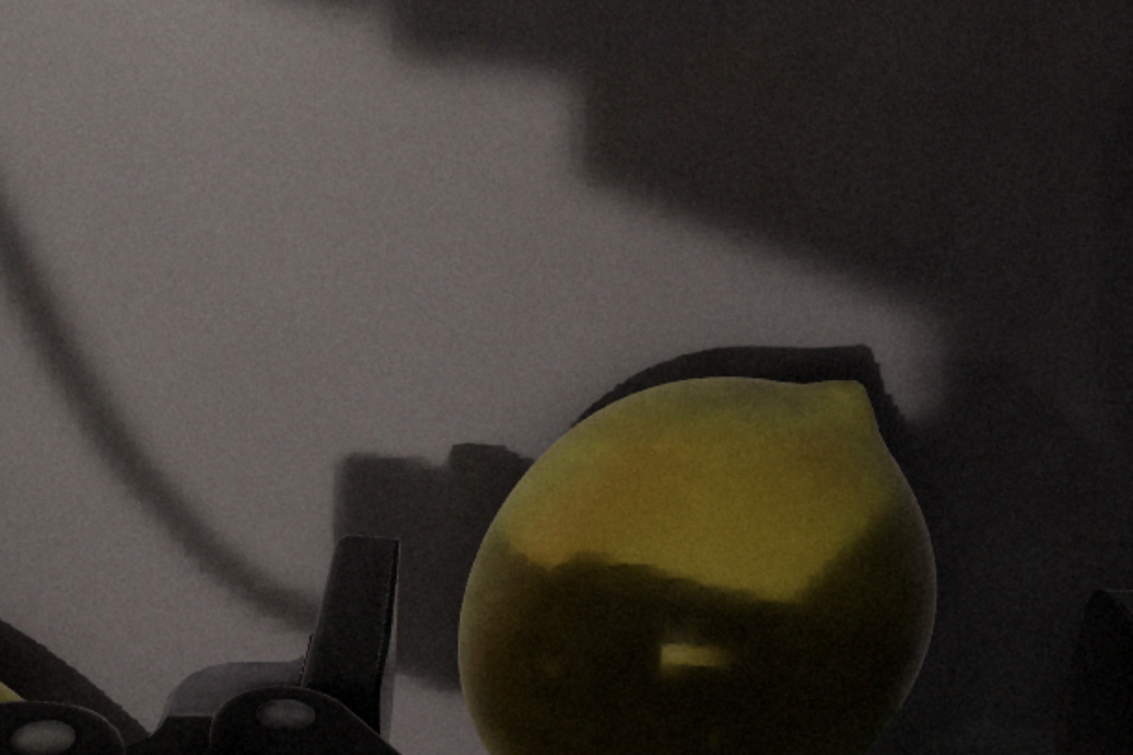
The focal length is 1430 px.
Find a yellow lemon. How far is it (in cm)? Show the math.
Pixel: (635, 618)
Opposite edges: (469, 714), (919, 507)
Span in the image = √((919 − 469)² + (714 − 507)²) = 495 px
Actual span ≈ 5.6 cm
Depth = focal length × actual span / span in the image = 1430 × 5.6 / 495 = 16.2 cm
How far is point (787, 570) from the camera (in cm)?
14.9
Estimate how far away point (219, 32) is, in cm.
17.7
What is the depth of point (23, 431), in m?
0.200
